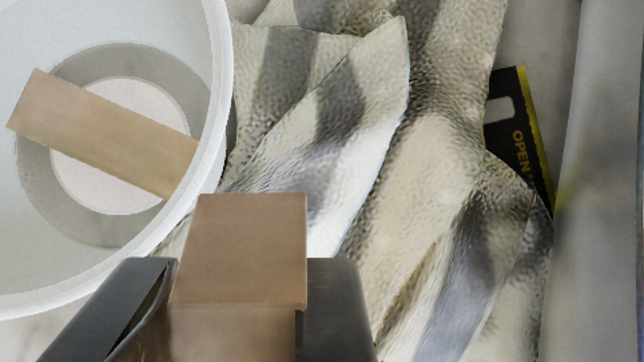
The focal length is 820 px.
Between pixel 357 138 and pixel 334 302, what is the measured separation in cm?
16.5

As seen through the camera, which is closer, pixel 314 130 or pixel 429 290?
pixel 429 290

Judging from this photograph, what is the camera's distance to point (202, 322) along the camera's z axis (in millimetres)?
80

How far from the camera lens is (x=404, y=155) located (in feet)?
0.904

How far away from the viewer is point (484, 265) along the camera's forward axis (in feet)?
0.835

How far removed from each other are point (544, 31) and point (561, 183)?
2.51 inches

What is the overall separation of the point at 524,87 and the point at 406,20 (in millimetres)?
54

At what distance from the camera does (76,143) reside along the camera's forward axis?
31.0cm

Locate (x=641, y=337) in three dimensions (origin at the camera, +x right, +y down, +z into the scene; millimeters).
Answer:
(80, 39, 205)

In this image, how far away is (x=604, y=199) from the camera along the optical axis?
0.243 metres

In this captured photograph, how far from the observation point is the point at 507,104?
32.8cm

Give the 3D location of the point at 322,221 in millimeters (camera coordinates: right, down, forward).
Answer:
(0, 12, 236)

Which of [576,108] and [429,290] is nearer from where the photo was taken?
[429,290]

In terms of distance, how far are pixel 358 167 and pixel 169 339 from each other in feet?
0.536

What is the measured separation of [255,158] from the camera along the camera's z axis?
0.287 metres

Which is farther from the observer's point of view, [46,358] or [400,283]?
[400,283]

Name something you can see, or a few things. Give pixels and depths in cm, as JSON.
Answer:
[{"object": "wooden block", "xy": [167, 151], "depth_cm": 31.0}]

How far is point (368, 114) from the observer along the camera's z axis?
251 millimetres
